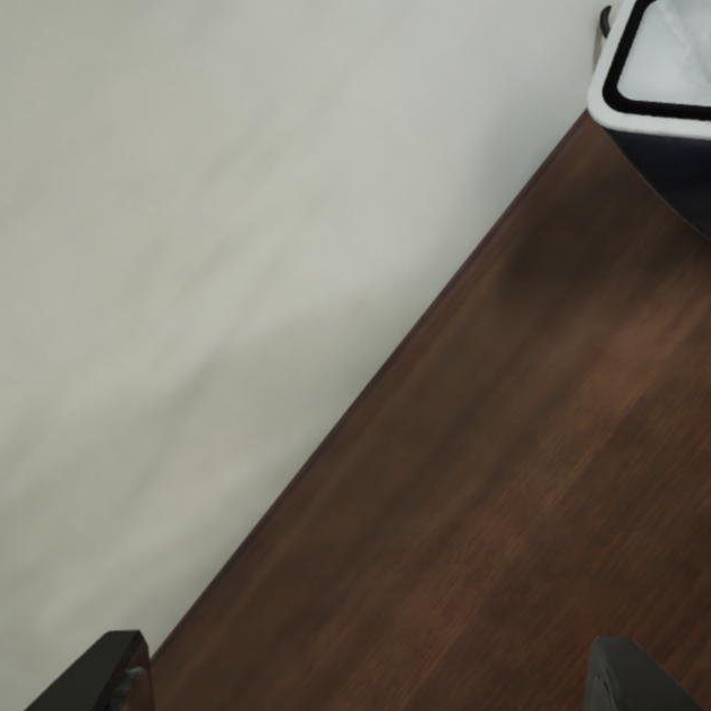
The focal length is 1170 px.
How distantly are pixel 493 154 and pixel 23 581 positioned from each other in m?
0.309

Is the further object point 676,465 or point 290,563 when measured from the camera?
point 290,563

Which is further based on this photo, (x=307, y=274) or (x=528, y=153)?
(x=528, y=153)

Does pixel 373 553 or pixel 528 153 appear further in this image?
pixel 528 153

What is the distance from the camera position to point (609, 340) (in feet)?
1.703

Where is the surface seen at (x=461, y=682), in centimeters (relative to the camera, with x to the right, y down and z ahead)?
(4.2, 12.8, 46.9)

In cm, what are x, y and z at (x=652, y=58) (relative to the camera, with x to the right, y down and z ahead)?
(12.4, -12.4, 48.5)

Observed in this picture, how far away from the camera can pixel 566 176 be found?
0.598 m

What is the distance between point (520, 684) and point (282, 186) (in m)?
0.241

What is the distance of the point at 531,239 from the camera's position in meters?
0.587

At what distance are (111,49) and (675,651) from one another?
319 millimetres

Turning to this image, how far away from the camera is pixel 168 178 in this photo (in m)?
0.508

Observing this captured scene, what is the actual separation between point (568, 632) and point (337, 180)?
0.232 m

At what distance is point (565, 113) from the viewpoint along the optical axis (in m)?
0.612

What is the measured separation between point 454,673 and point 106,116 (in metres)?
0.268

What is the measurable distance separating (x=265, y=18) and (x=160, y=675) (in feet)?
1.041

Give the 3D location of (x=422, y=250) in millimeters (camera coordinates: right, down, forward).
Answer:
(34, -53, 594)

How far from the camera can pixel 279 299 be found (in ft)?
1.833

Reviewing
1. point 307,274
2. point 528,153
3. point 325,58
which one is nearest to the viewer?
point 325,58

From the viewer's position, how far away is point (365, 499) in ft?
1.832

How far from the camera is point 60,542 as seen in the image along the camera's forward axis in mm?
542

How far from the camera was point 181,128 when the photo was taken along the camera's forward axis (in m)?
0.503

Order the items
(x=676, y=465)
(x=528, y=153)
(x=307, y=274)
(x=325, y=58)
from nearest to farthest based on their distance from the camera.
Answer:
(x=676, y=465) < (x=325, y=58) < (x=307, y=274) < (x=528, y=153)
